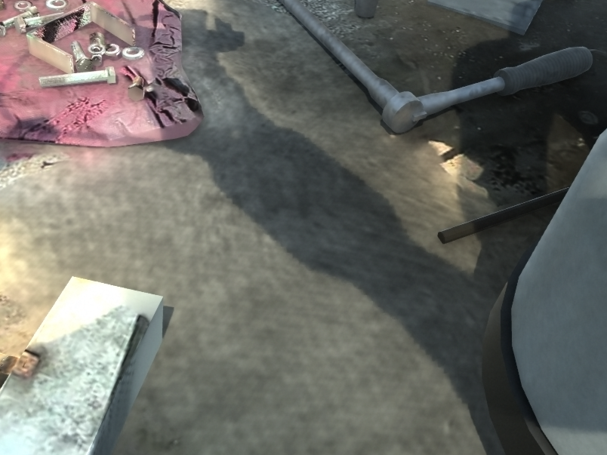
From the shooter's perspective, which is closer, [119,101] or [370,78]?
[119,101]

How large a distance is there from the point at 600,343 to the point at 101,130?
1.563ft

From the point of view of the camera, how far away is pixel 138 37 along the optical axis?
79.6 centimetres

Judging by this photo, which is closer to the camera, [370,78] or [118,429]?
[118,429]

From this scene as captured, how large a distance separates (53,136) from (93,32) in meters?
0.178

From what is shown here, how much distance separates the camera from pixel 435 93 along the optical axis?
767mm

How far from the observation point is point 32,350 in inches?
18.12

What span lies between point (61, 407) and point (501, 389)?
0.275 m

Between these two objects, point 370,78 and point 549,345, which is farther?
point 370,78

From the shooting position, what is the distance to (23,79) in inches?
28.16

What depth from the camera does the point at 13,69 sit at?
0.727m

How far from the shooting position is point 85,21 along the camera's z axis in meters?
0.794

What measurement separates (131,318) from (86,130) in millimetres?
249

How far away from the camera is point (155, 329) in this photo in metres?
0.524

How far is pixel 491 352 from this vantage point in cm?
50.1

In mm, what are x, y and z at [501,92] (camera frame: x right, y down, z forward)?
(213, -145, 813)

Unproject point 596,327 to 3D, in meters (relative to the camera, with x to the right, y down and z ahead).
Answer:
(0.149, 0.051, 0.381)
